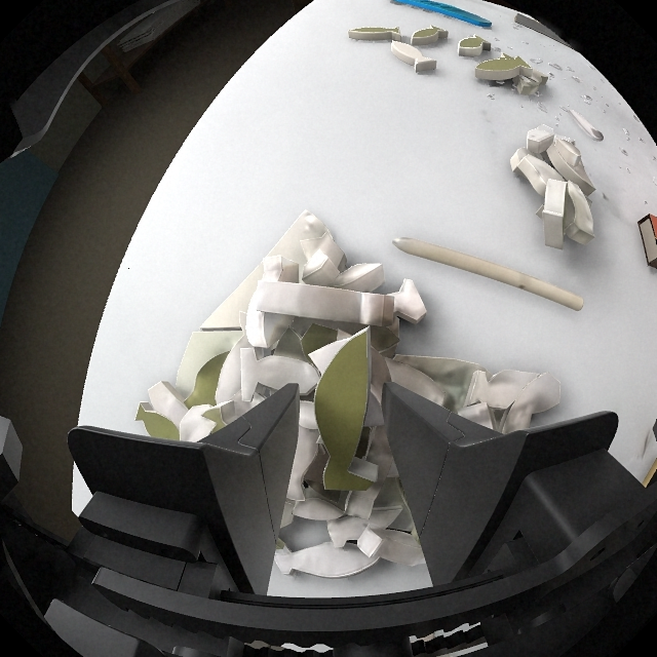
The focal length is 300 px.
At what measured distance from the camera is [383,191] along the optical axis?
0.169 meters

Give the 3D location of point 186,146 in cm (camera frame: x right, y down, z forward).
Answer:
(-12.2, -15.6, 20.4)

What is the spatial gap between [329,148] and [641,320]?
256mm

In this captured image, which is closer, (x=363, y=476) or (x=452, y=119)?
(x=363, y=476)

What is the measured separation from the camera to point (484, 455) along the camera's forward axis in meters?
0.046

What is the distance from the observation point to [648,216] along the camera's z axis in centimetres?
12.6

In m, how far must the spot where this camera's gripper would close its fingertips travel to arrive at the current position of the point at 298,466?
0.035

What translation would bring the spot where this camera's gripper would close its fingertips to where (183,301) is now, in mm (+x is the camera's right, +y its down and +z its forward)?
(-96, -43, 62)

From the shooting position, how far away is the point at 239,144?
0.194 metres

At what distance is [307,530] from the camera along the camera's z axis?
0.137 metres

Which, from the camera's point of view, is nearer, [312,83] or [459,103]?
[459,103]

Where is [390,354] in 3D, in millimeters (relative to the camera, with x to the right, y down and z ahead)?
(31, 13, 147)

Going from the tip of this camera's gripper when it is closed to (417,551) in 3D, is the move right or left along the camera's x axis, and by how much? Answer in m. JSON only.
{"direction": "right", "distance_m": 0.038}

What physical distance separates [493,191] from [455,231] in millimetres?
46

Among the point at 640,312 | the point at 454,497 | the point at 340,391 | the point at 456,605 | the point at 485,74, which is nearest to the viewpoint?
the point at 456,605

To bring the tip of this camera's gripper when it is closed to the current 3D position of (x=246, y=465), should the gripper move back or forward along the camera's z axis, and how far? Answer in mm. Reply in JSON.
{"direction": "back", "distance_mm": 60}

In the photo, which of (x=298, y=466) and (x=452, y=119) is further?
(x=452, y=119)

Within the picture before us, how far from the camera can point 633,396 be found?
0.396 ft

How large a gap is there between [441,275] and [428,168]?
76 millimetres

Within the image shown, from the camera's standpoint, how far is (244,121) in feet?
0.656

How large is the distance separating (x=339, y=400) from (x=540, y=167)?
18.0cm

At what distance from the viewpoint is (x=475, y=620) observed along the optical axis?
0.076ft

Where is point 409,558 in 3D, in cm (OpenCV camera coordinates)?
(3.9, 11.2, 11.2)

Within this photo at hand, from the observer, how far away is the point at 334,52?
21.1 centimetres

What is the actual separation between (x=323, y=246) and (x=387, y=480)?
123 millimetres

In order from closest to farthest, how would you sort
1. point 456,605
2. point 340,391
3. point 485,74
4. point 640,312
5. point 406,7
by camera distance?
1. point 456,605
2. point 340,391
3. point 640,312
4. point 485,74
5. point 406,7

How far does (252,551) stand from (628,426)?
0.224 m
